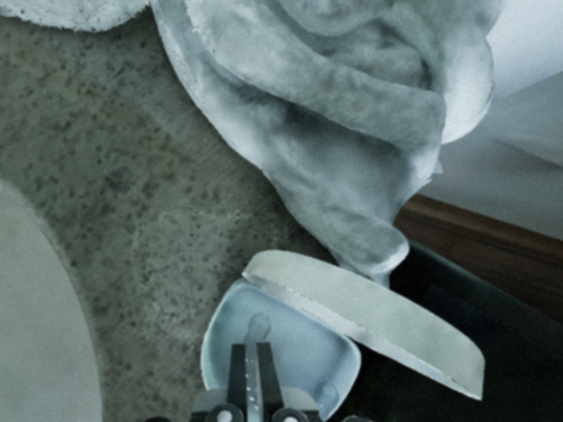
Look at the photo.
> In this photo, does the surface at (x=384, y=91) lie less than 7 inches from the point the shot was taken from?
yes
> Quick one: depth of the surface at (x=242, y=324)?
approx. 12.4 centimetres
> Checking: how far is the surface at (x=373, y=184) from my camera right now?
approx. 13.1 centimetres
